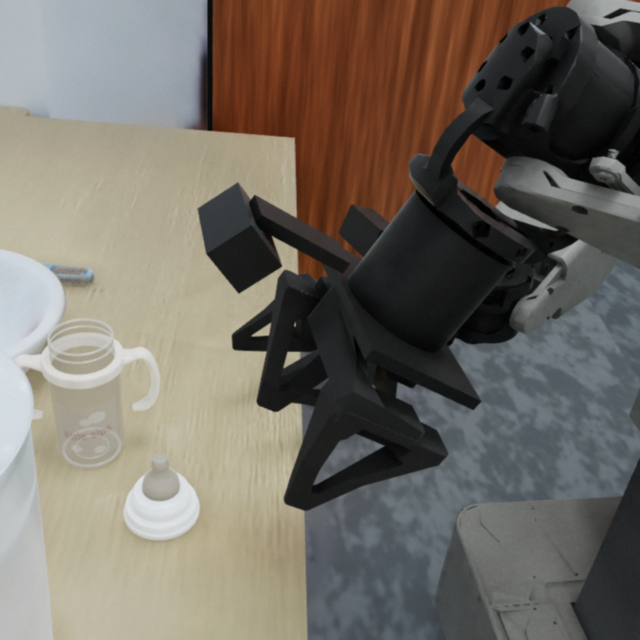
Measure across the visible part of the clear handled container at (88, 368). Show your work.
Physical span ≈ 10.1 cm
Edges: (65, 321), (124, 441)
Apparent span = √((124 − 65)² + (441 − 321)²) = 134 px
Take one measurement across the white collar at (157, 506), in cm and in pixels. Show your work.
Physical span ≈ 5.1 cm
Edges: (123, 509), (199, 504)
Apparent span = √((199 − 123)² + (509 − 504)²) = 76 px
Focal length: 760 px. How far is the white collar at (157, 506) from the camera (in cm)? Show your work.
Distance from the camera = focal length × physical span ÷ apparent span = 760 × 5.1 ÷ 76 = 51.0 cm
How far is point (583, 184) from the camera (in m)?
0.306
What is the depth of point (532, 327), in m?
0.627
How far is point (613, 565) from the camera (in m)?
0.966
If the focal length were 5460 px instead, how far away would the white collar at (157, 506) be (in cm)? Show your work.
Distance from the camera = focal length × physical span ÷ apparent span = 5460 × 5.1 ÷ 76 = 366.4 cm
